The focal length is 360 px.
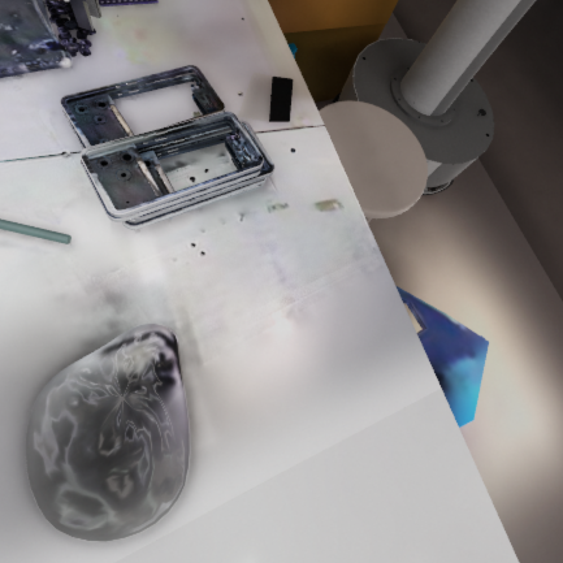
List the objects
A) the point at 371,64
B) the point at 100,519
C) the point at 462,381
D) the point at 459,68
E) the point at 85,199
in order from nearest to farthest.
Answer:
the point at 100,519 < the point at 85,199 < the point at 462,381 < the point at 459,68 < the point at 371,64

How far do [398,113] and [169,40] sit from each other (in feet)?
2.806

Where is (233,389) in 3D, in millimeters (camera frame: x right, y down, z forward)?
(-47, 106, 366)

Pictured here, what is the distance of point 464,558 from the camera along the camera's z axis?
365mm

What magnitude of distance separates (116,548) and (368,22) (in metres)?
1.491

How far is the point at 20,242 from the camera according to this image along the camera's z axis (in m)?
0.365

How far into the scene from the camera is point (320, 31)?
1.147 metres

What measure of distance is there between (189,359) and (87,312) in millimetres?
107

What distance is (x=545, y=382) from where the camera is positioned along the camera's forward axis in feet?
4.338

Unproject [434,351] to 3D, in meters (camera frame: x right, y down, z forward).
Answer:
(0.347, 0.154, 0.792)

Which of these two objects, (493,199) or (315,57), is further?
(493,199)

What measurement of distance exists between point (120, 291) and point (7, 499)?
185mm

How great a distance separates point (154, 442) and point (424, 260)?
4.162 feet

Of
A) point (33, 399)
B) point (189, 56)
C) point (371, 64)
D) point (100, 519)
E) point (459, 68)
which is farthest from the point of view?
point (371, 64)

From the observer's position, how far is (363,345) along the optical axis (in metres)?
0.409

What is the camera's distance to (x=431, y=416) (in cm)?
40.1

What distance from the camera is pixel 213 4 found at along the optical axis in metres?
0.519

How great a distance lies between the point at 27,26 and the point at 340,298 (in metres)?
0.495

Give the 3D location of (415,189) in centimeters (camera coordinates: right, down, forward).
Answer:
(34.8, -24.1, 89.1)

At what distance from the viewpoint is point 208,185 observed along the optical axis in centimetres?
37.6

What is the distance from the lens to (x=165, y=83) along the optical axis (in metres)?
0.449

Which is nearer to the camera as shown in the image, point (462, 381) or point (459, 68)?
point (462, 381)

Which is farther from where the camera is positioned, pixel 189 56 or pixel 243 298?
pixel 189 56
